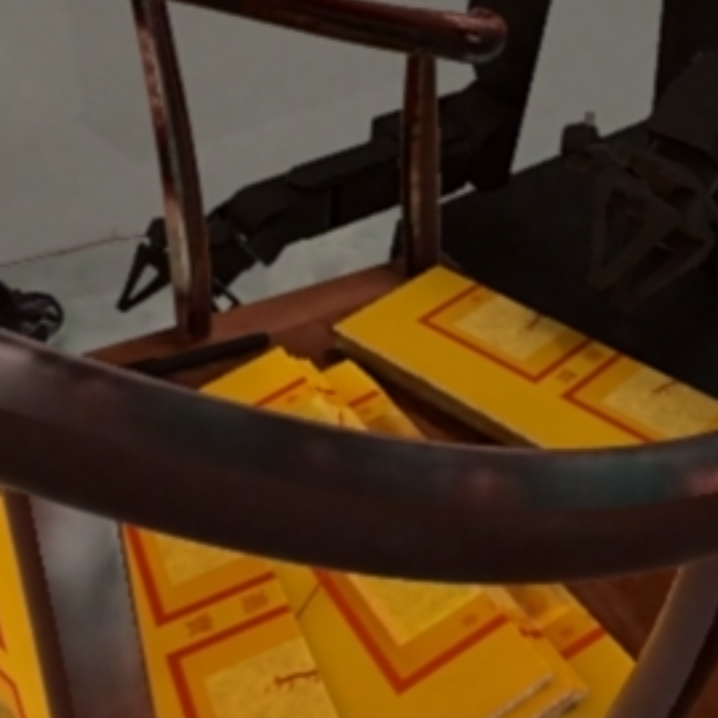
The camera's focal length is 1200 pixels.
Q1. At what distance from the camera does the spot at [156, 345] appear? Answer in cm. Round it.
A1. 95

Q2. Depth reading at the spot at [140, 249]? Answer in cm. Round it.
A2. 135

Q3. Can you tell how far the spot at [294, 230] is from the camera? Answer in cm. Round it.
A3. 134

Q4. The yellow sheet at pixel [527, 385] is less than 60 cm from camera, true? (Y/N)
A4. N

Q5. Please give distance of the yellow sheet at pixel [527, 385] from the yellow sheets at pixel [455, 708]. Answer in cm. Round it.
A5. 27

Q6. Of the yellow sheets at pixel [455, 708] and the spot at [588, 297], which is a longer way from the camera?
A6. spot at [588, 297]

Q7. Find the depth of the spot at [569, 705]. Answer in cm. Round it.
A7. 64

